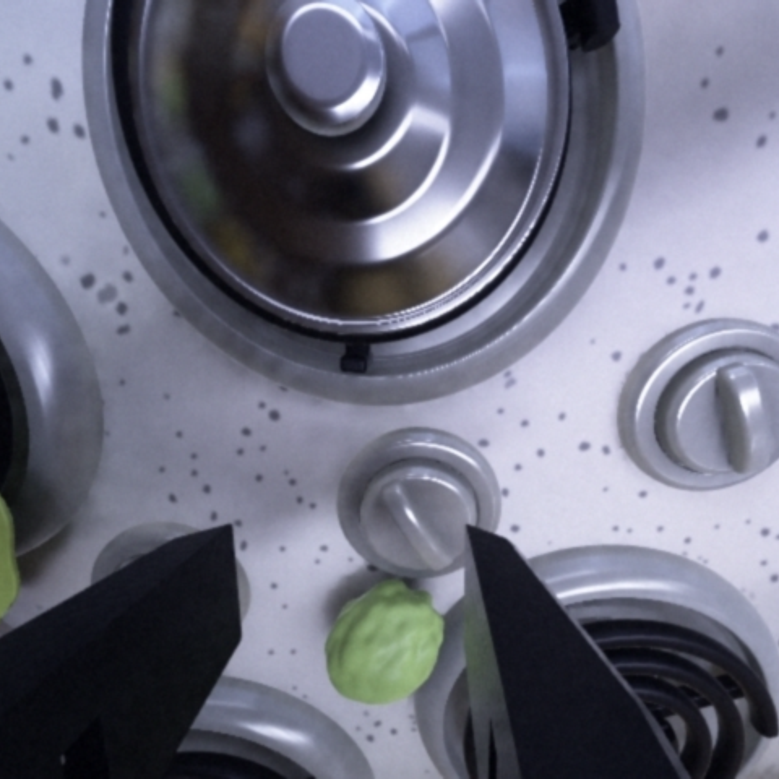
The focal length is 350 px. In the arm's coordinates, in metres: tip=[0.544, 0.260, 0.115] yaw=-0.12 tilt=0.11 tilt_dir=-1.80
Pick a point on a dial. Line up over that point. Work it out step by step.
Dial: pixel (708, 417)
Going straight down, the gripper lands at: (379, 483)
Error right in the picture ≈ 0.094 m
Error up in the picture ≈ 0.021 m
Picture right, in the arm's axes = (cos(yaw), sin(yaw)) = (cos(-0.12), sin(-0.12)) = (0.993, -0.120)
Picture up, in the arm's axes = (-sin(yaw), cos(yaw)) = (0.120, 0.993)
Move = error right × picture right + error up × picture up = 0.094 × (0.993, -0.120) + 0.021 × (0.120, 0.993) = (0.096, 0.010) m
Goal = tip + move = (0.544, 0.260) + (0.096, 0.010) = (0.640, 0.270) m
Length of the move = √(0.096² + 0.010²) = 0.097 m
Already lined up (within 0.02 m)? 0.097 ≥ 0.02, so no
